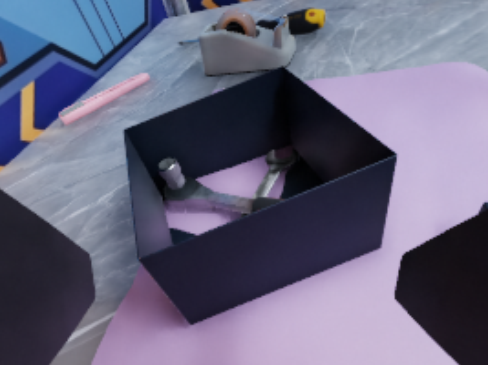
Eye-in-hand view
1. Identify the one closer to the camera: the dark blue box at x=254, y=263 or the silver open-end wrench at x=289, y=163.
The dark blue box is in front.
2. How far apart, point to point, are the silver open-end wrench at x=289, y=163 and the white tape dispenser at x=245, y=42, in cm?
21 centimetres or so.
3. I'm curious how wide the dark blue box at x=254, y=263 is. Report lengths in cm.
13 centimetres or so.
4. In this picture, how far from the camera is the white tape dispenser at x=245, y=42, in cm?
38 centimetres or so.
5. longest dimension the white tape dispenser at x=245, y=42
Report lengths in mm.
Maybe 117 millimetres.
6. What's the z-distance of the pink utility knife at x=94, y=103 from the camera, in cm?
44 centimetres, roughly.
